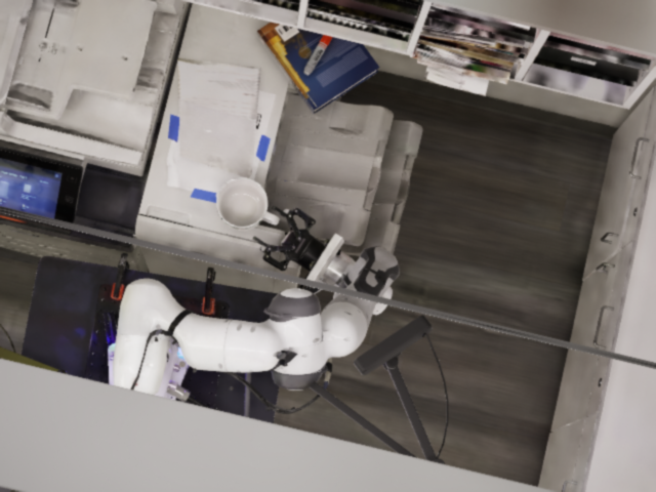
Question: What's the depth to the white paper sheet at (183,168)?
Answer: 4.49 meters

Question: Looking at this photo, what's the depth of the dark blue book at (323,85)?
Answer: 4.49 meters

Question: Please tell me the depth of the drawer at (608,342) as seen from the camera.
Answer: 4.71 meters

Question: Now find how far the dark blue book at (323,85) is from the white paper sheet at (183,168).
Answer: 0.39 meters

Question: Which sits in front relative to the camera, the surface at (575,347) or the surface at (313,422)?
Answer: The surface at (575,347)

